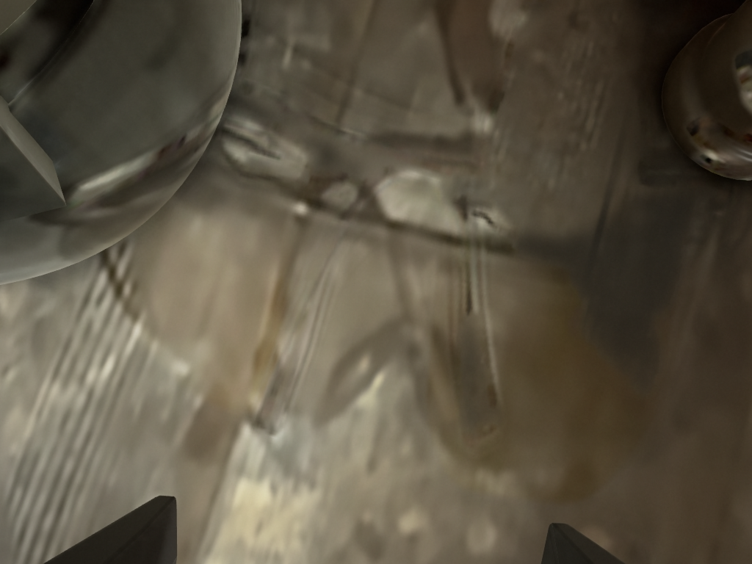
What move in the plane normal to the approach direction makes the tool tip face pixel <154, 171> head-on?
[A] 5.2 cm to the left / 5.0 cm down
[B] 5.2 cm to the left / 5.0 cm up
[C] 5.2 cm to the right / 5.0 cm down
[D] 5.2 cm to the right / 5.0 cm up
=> [B]
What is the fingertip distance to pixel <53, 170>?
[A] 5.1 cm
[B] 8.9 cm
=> [B]
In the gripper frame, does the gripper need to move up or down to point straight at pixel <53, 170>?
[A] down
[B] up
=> [B]
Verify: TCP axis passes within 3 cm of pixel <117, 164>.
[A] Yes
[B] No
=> [B]
